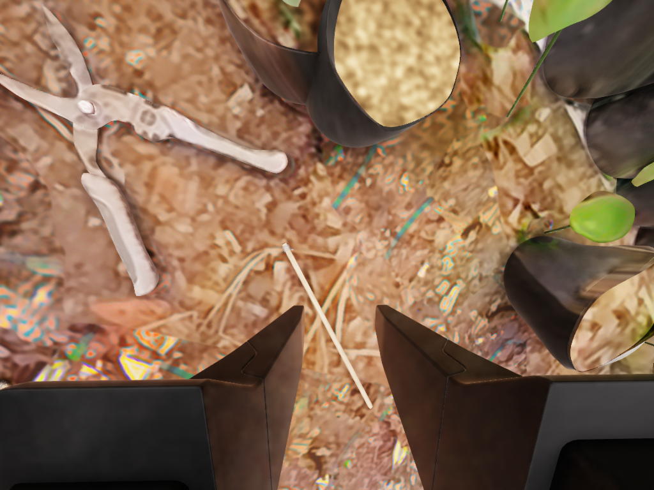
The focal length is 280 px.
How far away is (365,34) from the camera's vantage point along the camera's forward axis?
0.543 feet

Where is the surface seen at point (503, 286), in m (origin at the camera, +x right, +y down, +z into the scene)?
(0.221, 0.052, 0.346)

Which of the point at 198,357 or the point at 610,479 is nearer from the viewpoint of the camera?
the point at 610,479

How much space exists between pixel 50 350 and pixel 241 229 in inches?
6.89

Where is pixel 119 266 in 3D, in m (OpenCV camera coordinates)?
(-0.173, 0.018, 0.230)

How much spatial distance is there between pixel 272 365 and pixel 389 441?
366mm

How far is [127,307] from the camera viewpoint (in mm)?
236

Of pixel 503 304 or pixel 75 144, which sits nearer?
pixel 75 144

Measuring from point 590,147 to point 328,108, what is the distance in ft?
0.990

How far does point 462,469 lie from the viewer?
0.172ft

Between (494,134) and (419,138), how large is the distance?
3.03 inches

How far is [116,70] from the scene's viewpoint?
0.668 feet

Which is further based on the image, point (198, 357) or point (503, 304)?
point (503, 304)

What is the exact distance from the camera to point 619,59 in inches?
8.53

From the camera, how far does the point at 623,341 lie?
23.9 centimetres

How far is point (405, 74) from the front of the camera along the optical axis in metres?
0.176

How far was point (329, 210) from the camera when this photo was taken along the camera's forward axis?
0.895 ft
